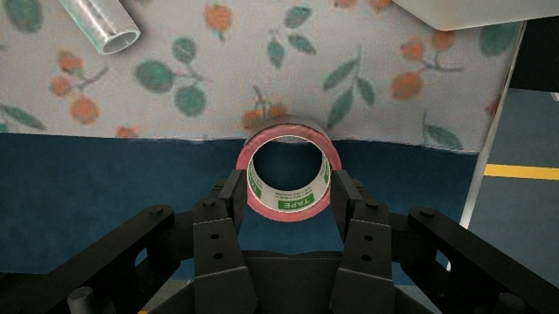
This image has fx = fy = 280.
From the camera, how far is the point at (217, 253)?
It's roughly 7.3 centimeters from the lens.
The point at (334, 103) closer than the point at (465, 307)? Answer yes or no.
No.
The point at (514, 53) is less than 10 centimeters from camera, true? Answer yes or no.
No.
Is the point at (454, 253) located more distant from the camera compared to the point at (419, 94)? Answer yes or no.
No.
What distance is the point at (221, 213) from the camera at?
The depth is 10.2 centimeters.
